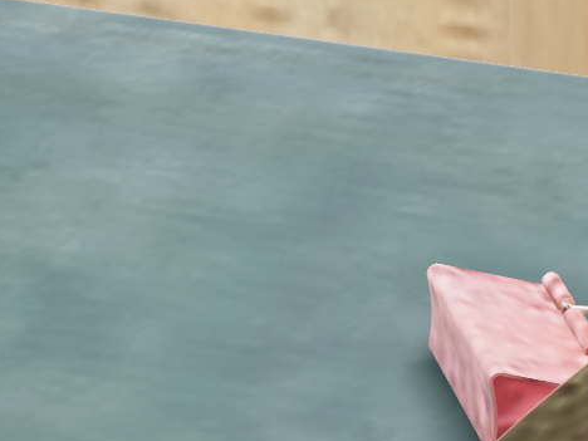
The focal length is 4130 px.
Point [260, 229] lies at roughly 624 mm from the camera.
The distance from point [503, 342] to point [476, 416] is 11 mm.
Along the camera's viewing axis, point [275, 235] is 622 mm out.
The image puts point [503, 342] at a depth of 564 mm.
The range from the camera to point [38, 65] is 677 mm.
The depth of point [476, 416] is 566 mm.
